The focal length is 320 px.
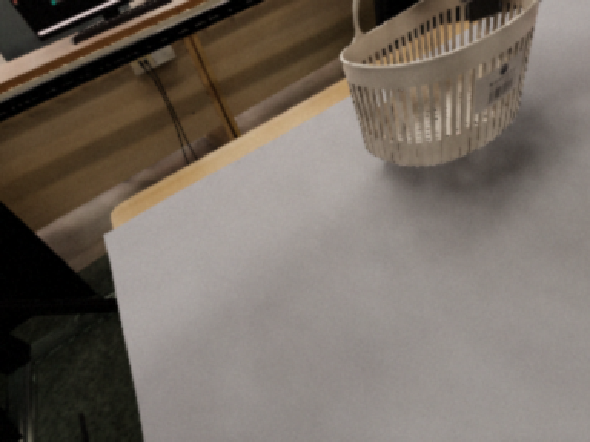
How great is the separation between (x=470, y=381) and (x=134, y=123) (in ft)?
4.98

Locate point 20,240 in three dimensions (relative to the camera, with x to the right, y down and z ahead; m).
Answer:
(-0.890, 0.063, 1.058)

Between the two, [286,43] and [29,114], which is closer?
[29,114]

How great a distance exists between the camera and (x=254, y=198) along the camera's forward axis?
39.1 centimetres

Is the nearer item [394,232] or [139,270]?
[394,232]

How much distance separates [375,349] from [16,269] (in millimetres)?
1367

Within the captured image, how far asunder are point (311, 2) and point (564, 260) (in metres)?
1.73

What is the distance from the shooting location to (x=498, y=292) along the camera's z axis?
234 millimetres

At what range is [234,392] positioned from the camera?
0.24 m

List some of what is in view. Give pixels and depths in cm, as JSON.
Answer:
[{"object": "white slotted basket", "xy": [501, 86], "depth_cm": 25.0}]

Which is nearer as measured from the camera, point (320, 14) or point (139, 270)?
point (139, 270)

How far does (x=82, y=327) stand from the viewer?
120.5 cm

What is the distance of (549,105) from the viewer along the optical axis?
363mm

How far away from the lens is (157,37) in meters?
0.95

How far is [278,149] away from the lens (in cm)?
45.5

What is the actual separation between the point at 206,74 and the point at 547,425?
160.3 cm

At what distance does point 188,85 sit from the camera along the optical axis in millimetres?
1438

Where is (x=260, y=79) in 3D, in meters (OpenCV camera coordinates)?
(-0.172, -0.705, 1.613)
